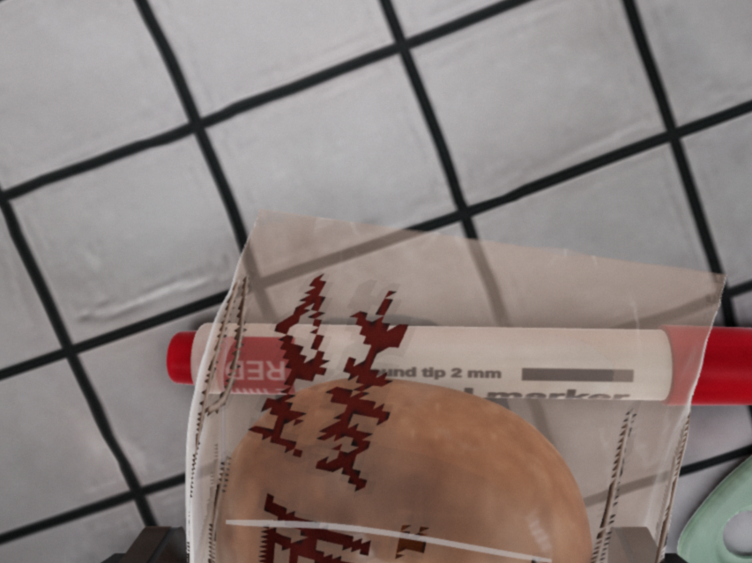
The point at 737,343 lies roughly 8.3 cm from the fingertips.
